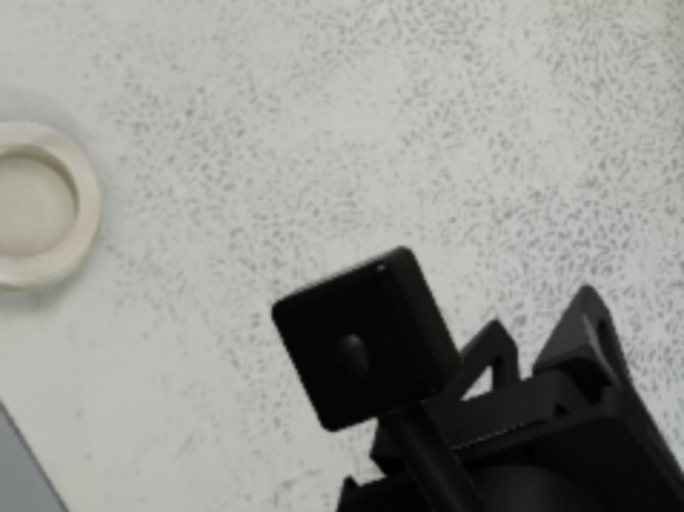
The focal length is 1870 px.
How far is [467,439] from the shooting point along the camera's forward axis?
57.4 cm

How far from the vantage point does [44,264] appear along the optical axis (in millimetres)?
699

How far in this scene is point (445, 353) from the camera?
529 mm

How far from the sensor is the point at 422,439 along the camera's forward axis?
0.535 metres

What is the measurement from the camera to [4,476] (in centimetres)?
70.0

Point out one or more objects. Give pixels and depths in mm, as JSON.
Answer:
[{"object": "short hollow cylinder", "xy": [15, 195], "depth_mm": 721}]

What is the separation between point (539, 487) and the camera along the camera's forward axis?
554 millimetres

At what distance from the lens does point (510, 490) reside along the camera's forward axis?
55.2 centimetres

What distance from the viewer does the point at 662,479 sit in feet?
1.816
